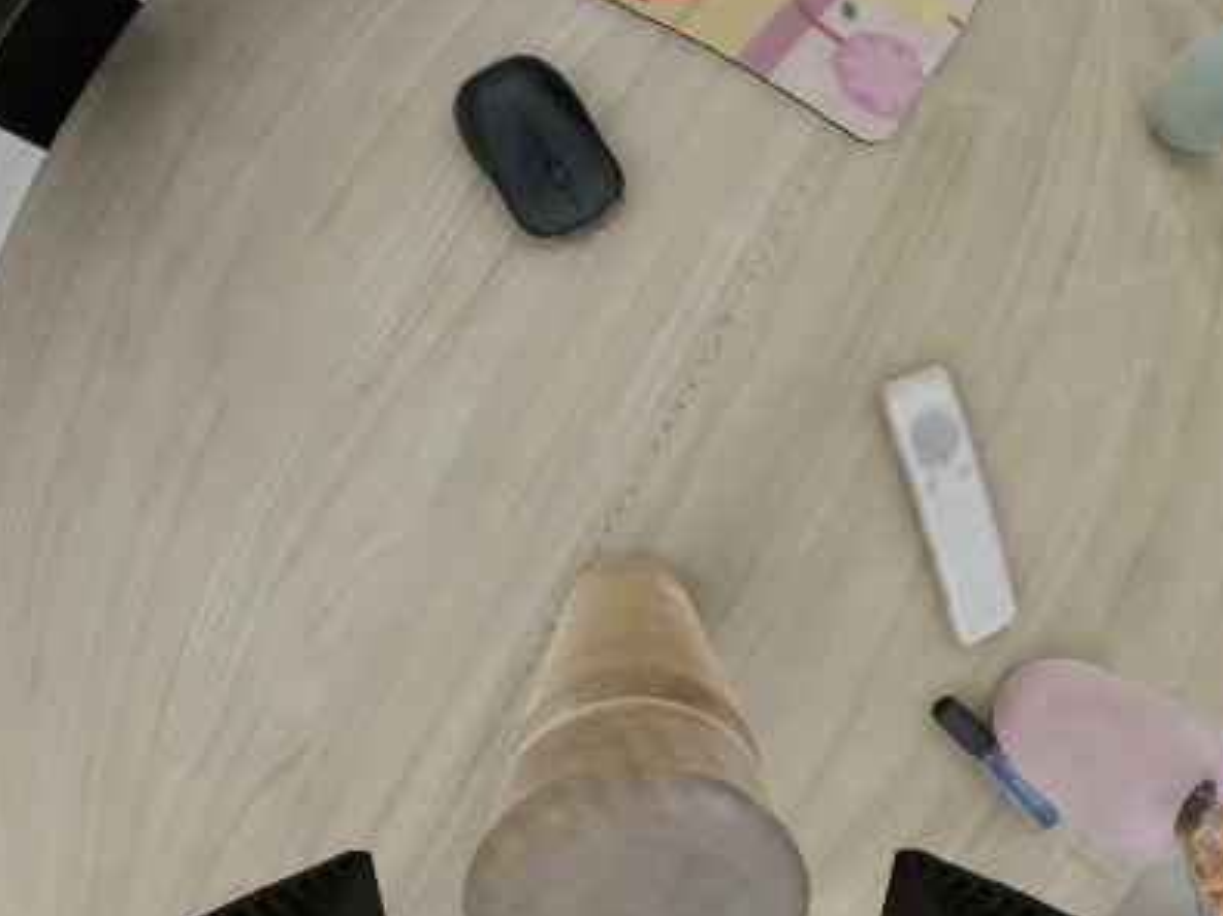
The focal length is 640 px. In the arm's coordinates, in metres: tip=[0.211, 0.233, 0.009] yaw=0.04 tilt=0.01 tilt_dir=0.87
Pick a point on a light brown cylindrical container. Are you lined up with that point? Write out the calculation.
Light brown cylindrical container: at (645, 608)
Where the gripper would land: (631, 810)
Offset right in the image ≈ 0.005 m
Offset up in the image ≈ 0.034 m
Image right, in the arm's axes = (cos(yaw), sin(yaw)) = (cos(0.04), sin(0.04)) = (0.999, 0.040)
Image up, in the arm's axes = (-sin(yaw), cos(yaw)) = (-0.040, 0.999)
Move = offset right · image right + offset up · image up = 0.005 · (0.999, 0.040) + 0.034 · (-0.040, 0.999) = (0.004, 0.034) m
New position = tip + move = (0.211, 0.233) + (0.004, 0.034) = (0.215, 0.267) m
Length of the move = √(0.004² + 0.034²) = 0.034 m
Lined up (within 0.02 m)? 0.034 ≥ 0.02, so no
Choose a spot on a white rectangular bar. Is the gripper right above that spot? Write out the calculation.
White rectangular bar: at (967, 533)
Where the gripper would land: (631, 810)
Offset right in the image ≈ 0.173 m
Offset up in the image ≈ 0.045 m
Image right, in the arm's axes = (cos(yaw), sin(yaw)) = (cos(0.04), sin(0.04)) = (0.999, 0.040)
Image up, in the arm's axes = (-sin(yaw), cos(yaw)) = (-0.040, 0.999)
Move = offset right · image right + offset up · image up = 0.173 · (0.999, 0.040) + 0.045 · (-0.040, 0.999) = (0.171, 0.052) m
New position = tip + move = (0.211, 0.233) + (0.171, 0.052) = (0.382, 0.285) m
Length of the move = √(0.171² + 0.052²) = 0.179 m
Lined up (within 0.02 m)? 0.179 ≥ 0.02, so no
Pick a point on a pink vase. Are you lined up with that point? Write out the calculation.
Pink vase: at (1075, 725)
Where the gripper would land: (631, 810)
Offset right in the image ≈ 0.203 m
Offset up in the image ≈ -0.035 m (measured parallel to the ground, though from here the point appears above the landing spot)
Image right, in the arm's axes = (cos(yaw), sin(yaw)) = (cos(0.04), sin(0.04)) = (0.999, 0.040)
Image up, in the arm's axes = (-sin(yaw), cos(yaw)) = (-0.040, 0.999)
Move = offset right · image right + offset up · image up = 0.203 · (0.999, 0.040) + (-0.035) · (-0.040, 0.999) = (0.204, -0.027) m
New position = tip + move = (0.211, 0.233) + (0.204, -0.027) = (0.415, 0.206) m
Length of the move = √(0.204² + (-0.027)²) = 0.206 m
Lined up (within 0.02 m)? 0.206 ≥ 0.02, so no
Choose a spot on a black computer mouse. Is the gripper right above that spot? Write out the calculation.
Black computer mouse: at (527, 122)
Where the gripper would land: (631, 810)
Offset right in the image ≈ -0.046 m
Offset up in the image ≈ 0.242 m
Image right, in the arm's axes = (cos(yaw), sin(yaw)) = (cos(0.04), sin(0.04)) = (0.999, 0.040)
Image up, in the arm's axes = (-sin(yaw), cos(yaw)) = (-0.040, 0.999)
Move = offset right · image right + offset up · image up = -0.046 · (0.999, 0.040) + 0.242 · (-0.040, 0.999) = (-0.056, 0.240) m
New position = tip + move = (0.211, 0.233) + (-0.056, 0.240) = (0.155, 0.473) m
Length of the move = √((-0.056)² + 0.240²) = 0.246 m
Lined up (within 0.02 m)? 0.246 ≥ 0.02, so no
